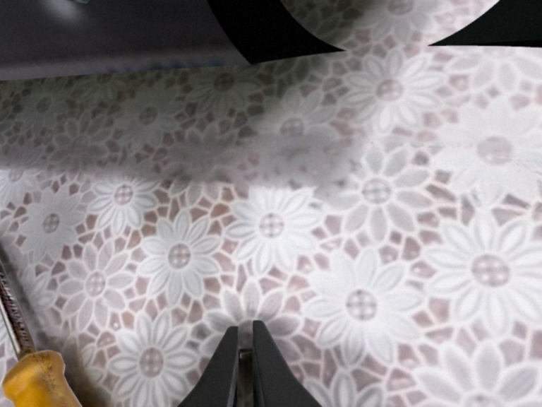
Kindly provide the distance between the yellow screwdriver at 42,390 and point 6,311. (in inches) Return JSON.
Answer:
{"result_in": 1.5}
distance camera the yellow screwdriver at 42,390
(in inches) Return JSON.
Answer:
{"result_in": 4.3}
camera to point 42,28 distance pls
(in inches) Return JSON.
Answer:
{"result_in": 0.7}
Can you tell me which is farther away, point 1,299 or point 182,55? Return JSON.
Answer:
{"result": "point 1,299"}
